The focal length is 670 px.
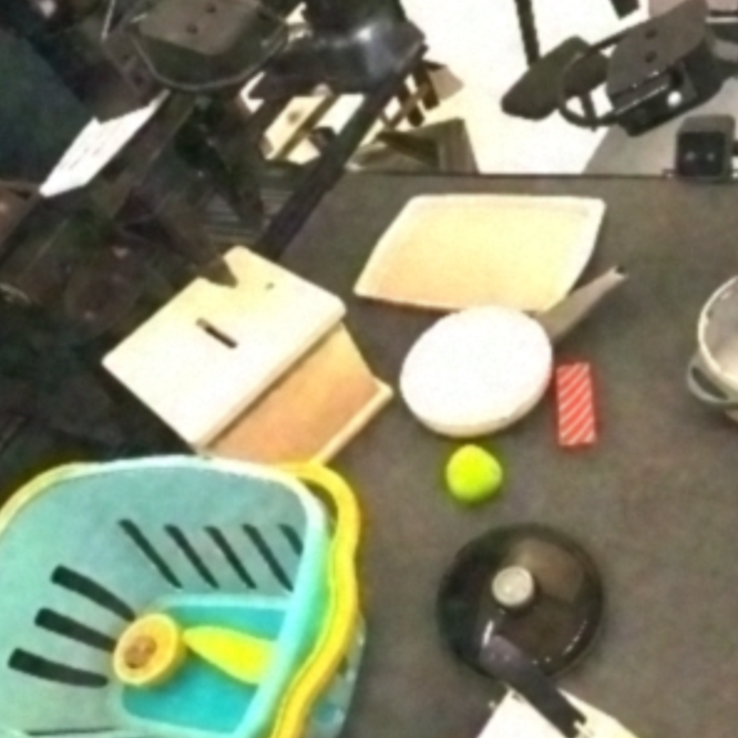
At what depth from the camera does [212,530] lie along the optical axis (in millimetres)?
565

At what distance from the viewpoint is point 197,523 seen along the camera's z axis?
464 millimetres

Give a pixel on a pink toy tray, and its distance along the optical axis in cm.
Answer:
[535, 252], 63.3 cm

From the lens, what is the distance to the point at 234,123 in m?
0.498

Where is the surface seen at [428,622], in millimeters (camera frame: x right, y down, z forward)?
(43, 175, 432)

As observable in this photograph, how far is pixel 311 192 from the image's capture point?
0.829m

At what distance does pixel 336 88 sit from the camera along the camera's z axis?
94.4 centimetres

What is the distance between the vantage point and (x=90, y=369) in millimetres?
645

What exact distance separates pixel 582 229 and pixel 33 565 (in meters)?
0.521

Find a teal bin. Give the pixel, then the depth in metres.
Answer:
[53,528], 0.482 metres

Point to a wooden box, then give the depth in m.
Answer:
[224, 354], 0.524 m

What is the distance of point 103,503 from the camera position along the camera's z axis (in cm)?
47.6

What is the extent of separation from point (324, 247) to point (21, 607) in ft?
1.513

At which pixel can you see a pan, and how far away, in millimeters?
[475, 349], 576 millimeters

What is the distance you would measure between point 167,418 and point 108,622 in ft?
0.523

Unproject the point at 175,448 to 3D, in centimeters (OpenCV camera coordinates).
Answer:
(-17.2, 8.2, 65.0)

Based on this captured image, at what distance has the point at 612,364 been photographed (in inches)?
20.30
